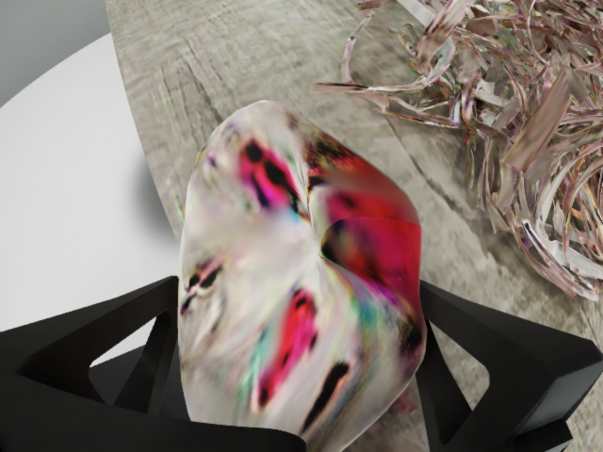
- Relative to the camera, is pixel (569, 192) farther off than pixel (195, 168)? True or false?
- True.
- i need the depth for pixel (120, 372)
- About 614 millimetres.
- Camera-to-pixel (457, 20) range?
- About 133 millimetres.
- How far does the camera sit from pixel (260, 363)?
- About 87 millimetres.
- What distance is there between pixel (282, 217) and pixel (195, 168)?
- About 39 millimetres.
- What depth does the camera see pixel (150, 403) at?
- About 83 millimetres.
